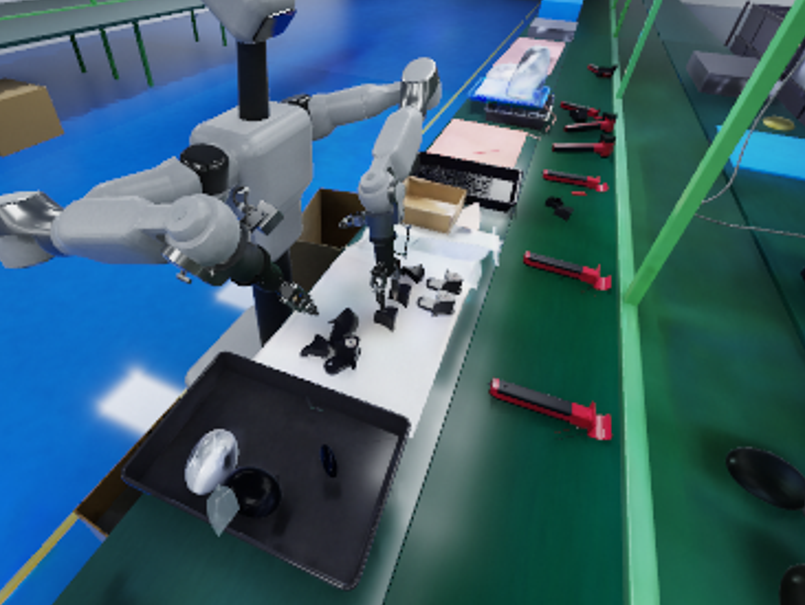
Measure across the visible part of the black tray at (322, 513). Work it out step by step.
Physical span ≈ 45.8 cm
Edge pixels: (176, 404), (384, 509)
Span in pixels = √((384 − 176)² + (509 − 404)²) = 233 px
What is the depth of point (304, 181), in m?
1.171
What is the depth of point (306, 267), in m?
1.727
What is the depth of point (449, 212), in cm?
157.3
